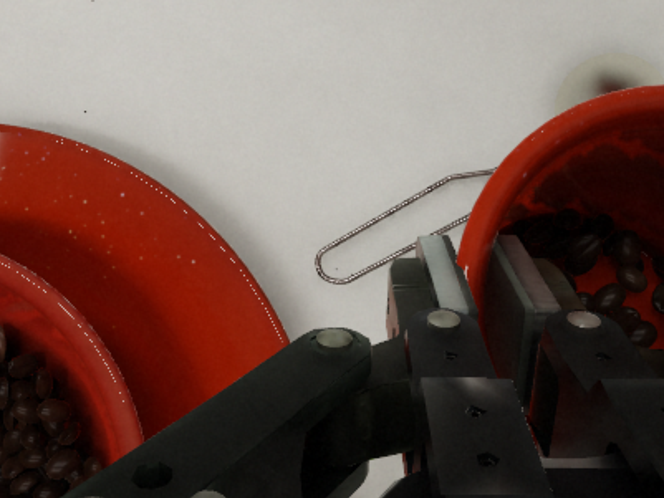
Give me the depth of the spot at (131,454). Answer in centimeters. 9.5 cm
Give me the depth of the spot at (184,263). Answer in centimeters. 25.7 cm
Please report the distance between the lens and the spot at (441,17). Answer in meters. 0.292 m
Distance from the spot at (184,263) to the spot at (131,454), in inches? 6.5 in
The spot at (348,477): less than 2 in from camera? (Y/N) N
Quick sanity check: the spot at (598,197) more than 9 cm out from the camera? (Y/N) Y
